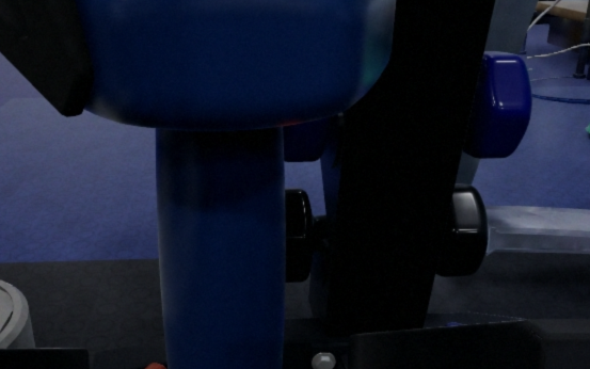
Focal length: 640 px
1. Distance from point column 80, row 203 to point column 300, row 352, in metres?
0.58
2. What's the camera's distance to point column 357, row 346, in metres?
0.11
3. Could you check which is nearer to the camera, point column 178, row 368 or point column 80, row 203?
point column 178, row 368
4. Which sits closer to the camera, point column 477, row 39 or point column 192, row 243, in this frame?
point column 192, row 243
